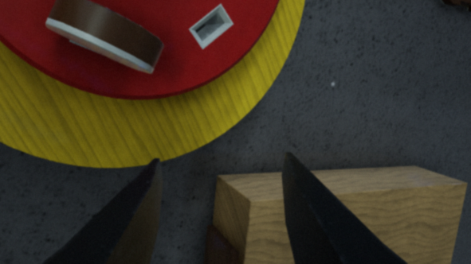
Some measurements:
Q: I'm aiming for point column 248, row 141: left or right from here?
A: right
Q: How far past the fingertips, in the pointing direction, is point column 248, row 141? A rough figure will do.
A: 10 cm
